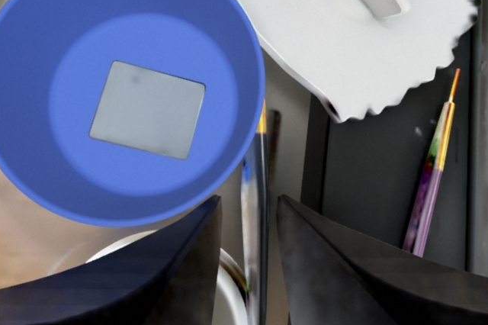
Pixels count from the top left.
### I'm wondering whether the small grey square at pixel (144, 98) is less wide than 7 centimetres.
yes

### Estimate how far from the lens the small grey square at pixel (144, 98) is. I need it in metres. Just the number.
0.117

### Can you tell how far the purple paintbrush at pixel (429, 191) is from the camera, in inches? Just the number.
4.1

